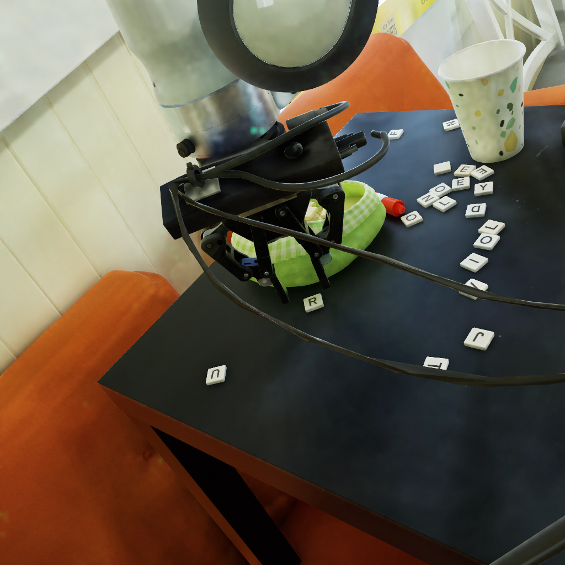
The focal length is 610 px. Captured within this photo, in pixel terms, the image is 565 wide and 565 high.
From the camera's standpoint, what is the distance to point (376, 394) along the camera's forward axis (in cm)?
49.9

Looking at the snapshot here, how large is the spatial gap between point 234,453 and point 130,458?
34.3 cm

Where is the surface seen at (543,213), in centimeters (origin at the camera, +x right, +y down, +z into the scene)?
(25.4, -6.7, 59.2)

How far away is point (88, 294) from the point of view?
886mm

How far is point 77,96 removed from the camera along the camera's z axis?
0.868m

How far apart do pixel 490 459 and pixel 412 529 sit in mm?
72

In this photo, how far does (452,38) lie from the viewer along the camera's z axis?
5.700 ft

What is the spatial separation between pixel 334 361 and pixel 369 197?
0.610 feet

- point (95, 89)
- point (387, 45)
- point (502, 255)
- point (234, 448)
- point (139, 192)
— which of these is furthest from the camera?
point (387, 45)

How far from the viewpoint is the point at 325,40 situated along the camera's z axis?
330 millimetres

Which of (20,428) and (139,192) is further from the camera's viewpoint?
(139,192)

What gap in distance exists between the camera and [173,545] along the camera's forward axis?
83.5cm

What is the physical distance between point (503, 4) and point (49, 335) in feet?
4.408

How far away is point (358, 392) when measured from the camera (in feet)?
1.665

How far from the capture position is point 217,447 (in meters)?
0.546

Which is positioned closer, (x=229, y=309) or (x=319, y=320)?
(x=319, y=320)

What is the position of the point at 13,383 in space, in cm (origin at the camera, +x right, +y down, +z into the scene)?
(-34.5, 12.9, 78.2)

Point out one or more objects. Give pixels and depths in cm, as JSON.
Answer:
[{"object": "white patterned cup", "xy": [488, 97], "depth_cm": 63.1}]
